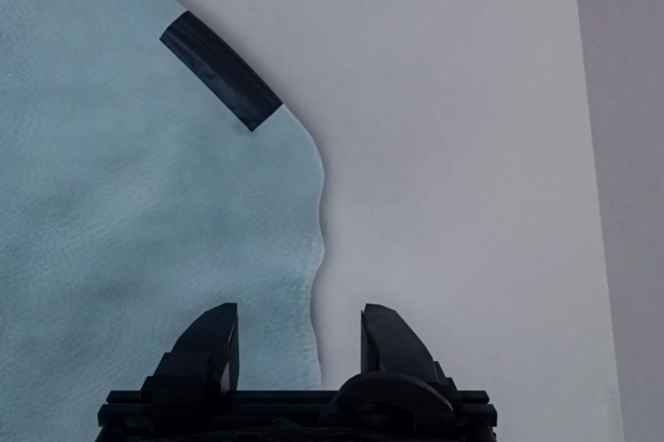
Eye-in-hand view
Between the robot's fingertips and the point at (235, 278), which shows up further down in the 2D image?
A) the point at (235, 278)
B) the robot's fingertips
B) the robot's fingertips
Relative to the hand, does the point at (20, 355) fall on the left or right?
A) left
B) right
A) left
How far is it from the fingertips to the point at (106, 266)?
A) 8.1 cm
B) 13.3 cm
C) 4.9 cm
A) 8.1 cm
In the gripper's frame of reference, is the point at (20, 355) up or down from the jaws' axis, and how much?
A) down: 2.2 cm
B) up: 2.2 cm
A) down: 2.2 cm
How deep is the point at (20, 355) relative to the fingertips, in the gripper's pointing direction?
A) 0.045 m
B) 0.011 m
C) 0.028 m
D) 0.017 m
C) 0.028 m
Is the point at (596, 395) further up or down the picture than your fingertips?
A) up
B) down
B) down
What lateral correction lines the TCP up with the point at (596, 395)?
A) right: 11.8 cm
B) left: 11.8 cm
A) right: 11.8 cm
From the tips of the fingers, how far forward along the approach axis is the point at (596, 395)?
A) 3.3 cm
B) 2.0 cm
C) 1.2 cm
A) 3.3 cm
